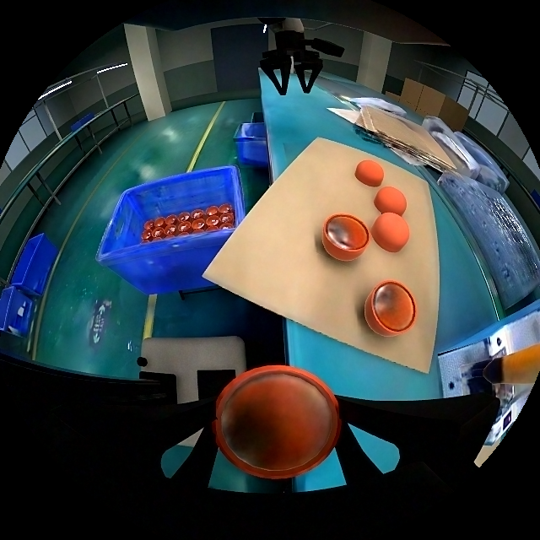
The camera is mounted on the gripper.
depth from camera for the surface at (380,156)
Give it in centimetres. 38.7 centimetres.
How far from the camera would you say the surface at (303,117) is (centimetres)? 50.4 centimetres.
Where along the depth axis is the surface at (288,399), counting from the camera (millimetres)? 70 millimetres.
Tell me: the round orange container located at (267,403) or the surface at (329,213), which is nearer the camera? The round orange container located at (267,403).
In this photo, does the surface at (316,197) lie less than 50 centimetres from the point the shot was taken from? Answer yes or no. Yes.
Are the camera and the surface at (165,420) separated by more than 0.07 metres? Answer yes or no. No.
